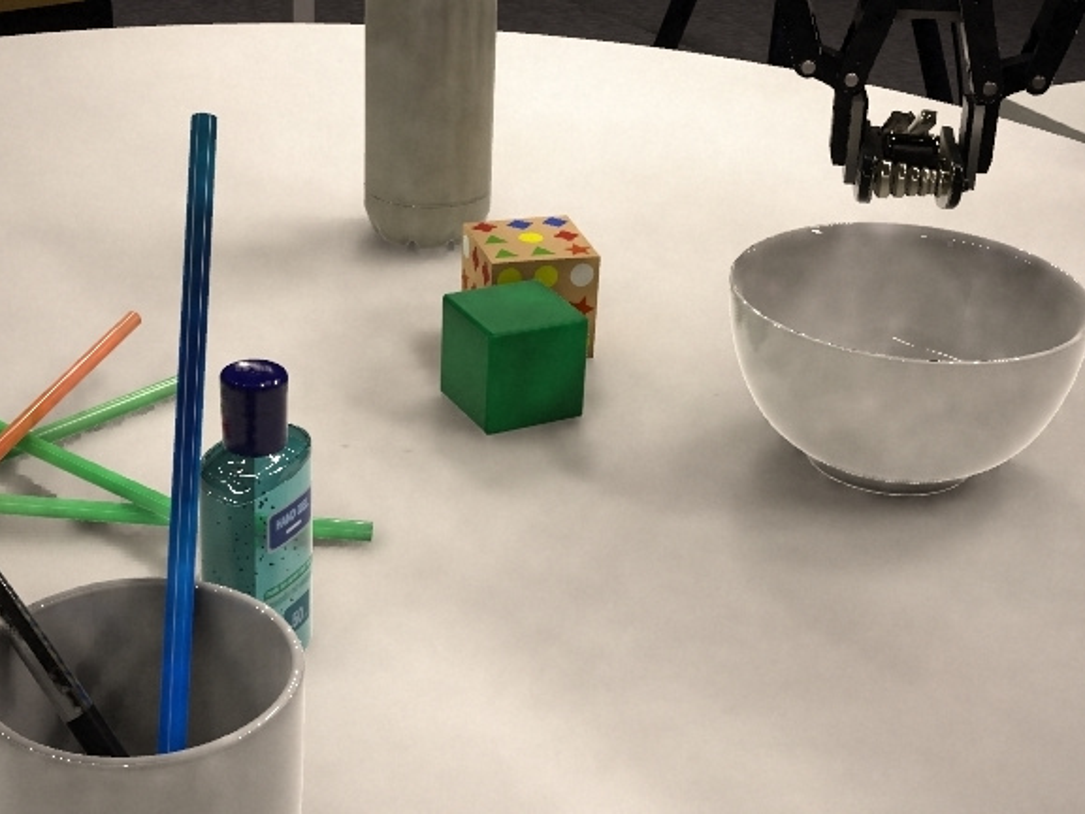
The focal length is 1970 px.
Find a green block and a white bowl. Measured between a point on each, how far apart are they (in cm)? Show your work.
Green block: at (524, 351), depth ≈ 86.7 cm
White bowl: at (916, 313), depth ≈ 91.1 cm
Offset across the image ≈ 18.3 cm
Depth offset = 91.1 - 86.7 = 4.4 cm
Distance = √(offset across the image² + depth offset²) = √(18.3² + 4.4²) = 18.8 cm
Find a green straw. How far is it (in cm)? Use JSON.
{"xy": [72, 513], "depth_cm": 78.6}
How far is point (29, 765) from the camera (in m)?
0.506
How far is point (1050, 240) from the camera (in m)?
1.118
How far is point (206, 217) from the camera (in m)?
0.597
